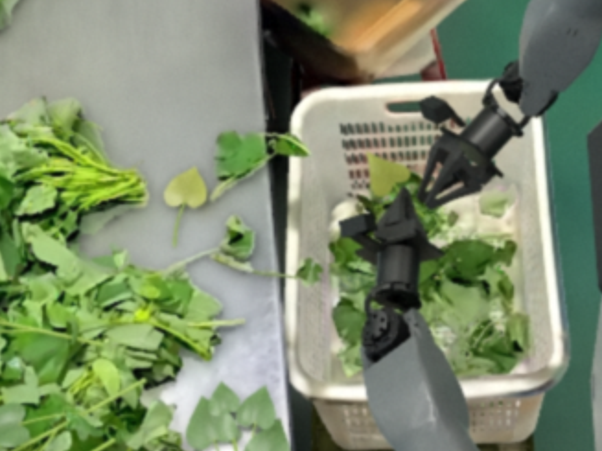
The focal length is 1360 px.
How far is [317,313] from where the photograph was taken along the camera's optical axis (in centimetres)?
234.4

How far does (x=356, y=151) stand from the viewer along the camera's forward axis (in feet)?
8.172

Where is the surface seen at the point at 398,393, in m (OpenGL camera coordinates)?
(0.119, -0.205, -1.658)

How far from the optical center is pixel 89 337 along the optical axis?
1781 mm

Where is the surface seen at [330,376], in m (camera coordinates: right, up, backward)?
(0.052, -0.266, -2.396)

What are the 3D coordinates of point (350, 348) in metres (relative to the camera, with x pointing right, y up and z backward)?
(0.088, -0.217, -2.396)

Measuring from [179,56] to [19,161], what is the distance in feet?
1.139

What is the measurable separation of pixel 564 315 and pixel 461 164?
0.384 meters

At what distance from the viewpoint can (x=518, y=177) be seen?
2497mm

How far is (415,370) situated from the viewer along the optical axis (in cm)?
165.5

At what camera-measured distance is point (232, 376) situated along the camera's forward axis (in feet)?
6.061

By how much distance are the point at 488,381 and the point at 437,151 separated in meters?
0.388

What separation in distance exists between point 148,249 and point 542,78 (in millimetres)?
613

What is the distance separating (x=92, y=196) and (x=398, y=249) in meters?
0.474

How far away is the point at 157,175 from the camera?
6.729 feet

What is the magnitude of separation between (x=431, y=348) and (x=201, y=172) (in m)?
0.517

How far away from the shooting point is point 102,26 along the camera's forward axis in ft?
7.322

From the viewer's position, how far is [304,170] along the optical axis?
232.0 centimetres
